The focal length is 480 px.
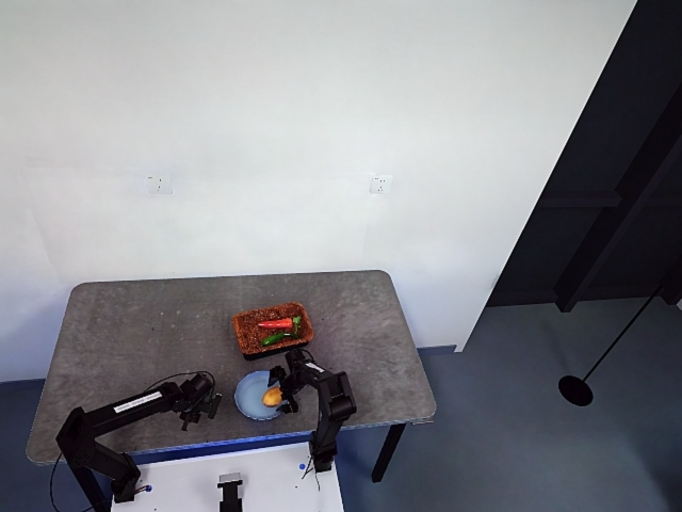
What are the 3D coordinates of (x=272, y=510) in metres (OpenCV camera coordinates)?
(-0.208, 0.770, 1.463)

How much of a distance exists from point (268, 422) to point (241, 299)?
1.909ft

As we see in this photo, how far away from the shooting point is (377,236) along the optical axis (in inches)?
84.91

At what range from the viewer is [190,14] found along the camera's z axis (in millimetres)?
1402

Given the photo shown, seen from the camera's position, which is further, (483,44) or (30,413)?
(30,413)

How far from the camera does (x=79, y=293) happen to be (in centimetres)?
197.5

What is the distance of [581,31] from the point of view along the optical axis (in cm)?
166.4

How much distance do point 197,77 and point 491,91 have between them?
1.03 meters

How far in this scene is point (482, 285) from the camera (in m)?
2.55

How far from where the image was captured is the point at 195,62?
1.50 meters

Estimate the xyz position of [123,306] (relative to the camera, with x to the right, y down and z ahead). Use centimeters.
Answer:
(-88.3, 20.5, 195.6)

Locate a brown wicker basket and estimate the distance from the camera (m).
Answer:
[241,320], 1.919 m

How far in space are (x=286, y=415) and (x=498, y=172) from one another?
1294 millimetres

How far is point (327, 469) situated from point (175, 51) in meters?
1.39

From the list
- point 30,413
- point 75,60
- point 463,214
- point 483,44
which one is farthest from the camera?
point 30,413

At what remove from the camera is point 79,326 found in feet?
6.10

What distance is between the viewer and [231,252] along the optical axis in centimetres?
206.1

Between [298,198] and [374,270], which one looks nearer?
[298,198]
